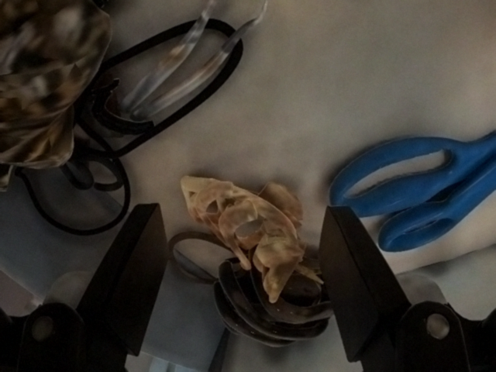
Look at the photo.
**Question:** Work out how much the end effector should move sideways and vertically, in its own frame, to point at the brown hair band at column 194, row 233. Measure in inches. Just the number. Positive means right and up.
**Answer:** (-1.1, -1.7)

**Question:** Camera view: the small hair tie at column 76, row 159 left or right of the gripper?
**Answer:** left

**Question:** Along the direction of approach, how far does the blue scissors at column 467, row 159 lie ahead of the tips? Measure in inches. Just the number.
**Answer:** 0.2

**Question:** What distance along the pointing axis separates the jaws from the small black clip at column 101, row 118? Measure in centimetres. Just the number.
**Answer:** 2.1

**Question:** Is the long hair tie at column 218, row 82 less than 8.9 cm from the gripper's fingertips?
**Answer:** yes

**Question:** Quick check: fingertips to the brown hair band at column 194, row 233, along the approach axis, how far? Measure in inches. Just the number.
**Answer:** 2.0

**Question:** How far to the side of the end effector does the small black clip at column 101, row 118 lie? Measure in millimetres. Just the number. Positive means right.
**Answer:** -52

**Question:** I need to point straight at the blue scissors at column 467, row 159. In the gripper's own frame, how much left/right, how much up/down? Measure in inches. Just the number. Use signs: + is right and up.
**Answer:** (3.3, 0.8)

